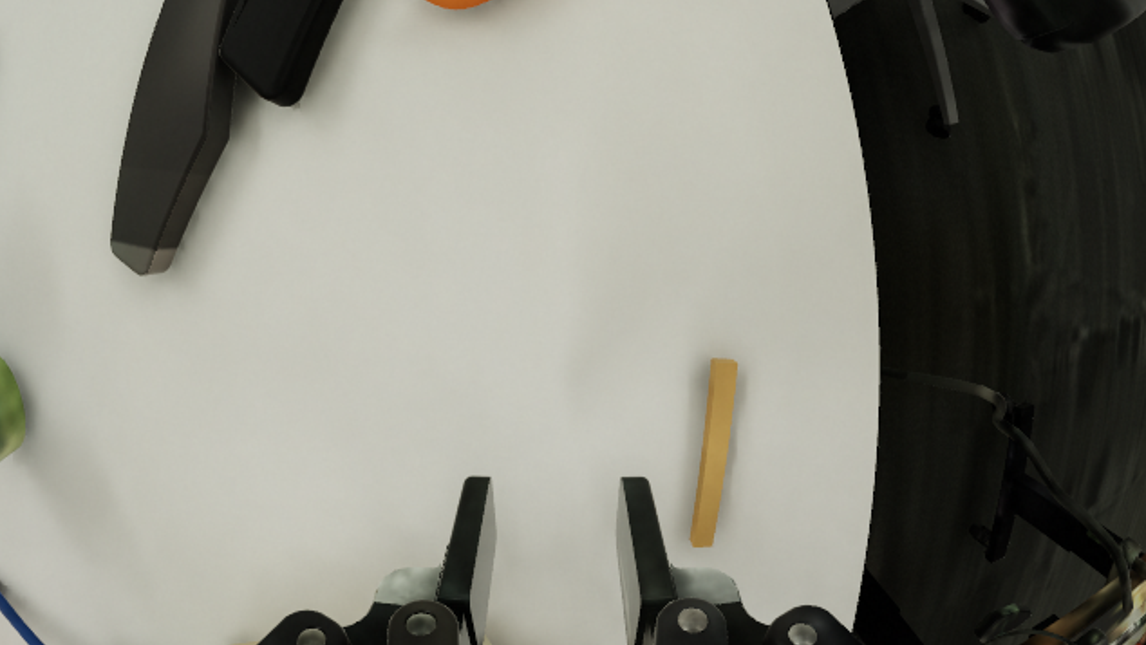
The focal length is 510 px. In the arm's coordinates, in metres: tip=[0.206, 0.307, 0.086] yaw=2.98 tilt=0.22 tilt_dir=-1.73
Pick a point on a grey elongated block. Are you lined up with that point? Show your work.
Grey elongated block: pixel (192, 84)
Where the gripper would land: (557, 450)
Error right in the image ~ -0.115 m
Error up in the image ~ 0.121 m
Image right, in the arm's axes = (cos(yaw), sin(yaw)) = (cos(2.98), sin(2.98)) = (-0.987, 0.161)
Image up, in the arm's axes = (-sin(yaw), cos(yaw)) = (-0.161, -0.987)
Move = error right * image right + error up * image up = -0.115 * (-0.987, 0.161) + 0.121 * (-0.161, -0.987) = (0.094, -0.138) m
New position = tip + move = (0.206, 0.307) + (0.094, -0.138) = (0.300, 0.169) m
Distance to move = sqrt(0.094**2 + (-0.138)**2) = 0.167 m
Lined up (within 0.02 m)? 0.167 >= 0.02, so no
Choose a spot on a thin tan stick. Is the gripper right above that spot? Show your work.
Thin tan stick: pixel (707, 514)
Where the gripper would land: (557, 450)
Error right in the image ~ 0.047 m
Error up in the image ~ -0.021 m
Image right, in the arm's axes = (cos(yaw), sin(yaw)) = (cos(2.98), sin(2.98)) = (-0.987, 0.161)
Image up, in the arm's axes = (-sin(yaw), cos(yaw)) = (-0.161, -0.987)
Move = error right * image right + error up * image up = 0.047 * (-0.987, 0.161) + (-0.021) * (-0.161, -0.987) = (-0.043, 0.028) m
New position = tip + move = (0.206, 0.307) + (-0.043, 0.028) = (0.163, 0.335) m
Distance to move = sqrt((-0.043)**2 + 0.028**2) = 0.051 m
Lined up (within 0.02 m)? 0.051 >= 0.02, so no
